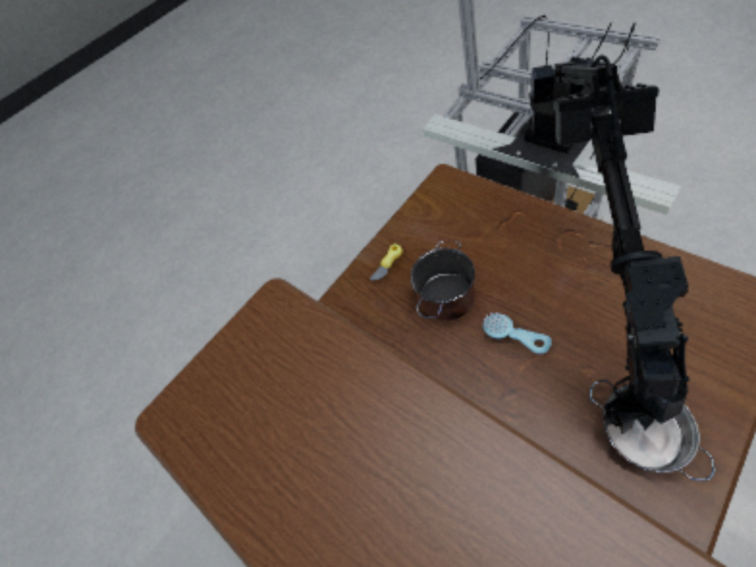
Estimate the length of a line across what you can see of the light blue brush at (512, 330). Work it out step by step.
Actual size ~ 9.9 cm
Opposite edges: (484, 321), (551, 344)
Size in the image = sqrt((551 - 484)**2 + (344 - 321)**2) = 71 px
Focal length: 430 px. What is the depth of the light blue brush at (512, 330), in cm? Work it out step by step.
Distance = focal length * actual size / size in the image = 430 * 9.9 / 71 = 60.0 cm
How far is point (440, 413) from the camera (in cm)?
47.3
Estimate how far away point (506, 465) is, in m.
0.433
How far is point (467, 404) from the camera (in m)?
0.473
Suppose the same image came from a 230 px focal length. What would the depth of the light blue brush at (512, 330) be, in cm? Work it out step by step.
Distance = focal length * actual size / size in the image = 230 * 9.9 / 71 = 32.1 cm
